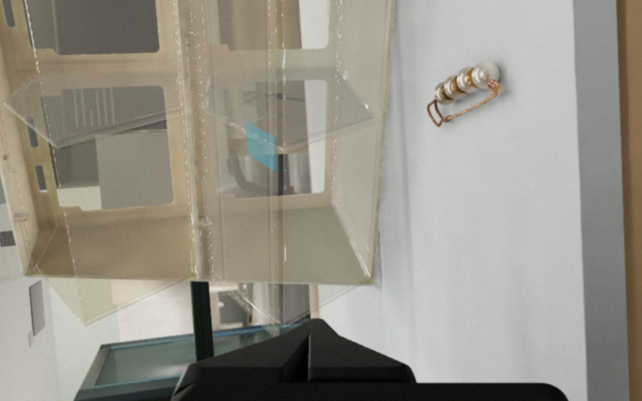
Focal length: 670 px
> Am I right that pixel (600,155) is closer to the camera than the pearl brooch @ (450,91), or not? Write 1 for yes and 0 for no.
1
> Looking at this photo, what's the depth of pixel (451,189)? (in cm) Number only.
33.2
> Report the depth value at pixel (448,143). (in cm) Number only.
33.1
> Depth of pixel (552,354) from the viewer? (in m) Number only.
0.248
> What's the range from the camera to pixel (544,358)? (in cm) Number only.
25.4
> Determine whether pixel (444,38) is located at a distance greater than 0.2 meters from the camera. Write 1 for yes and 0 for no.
1
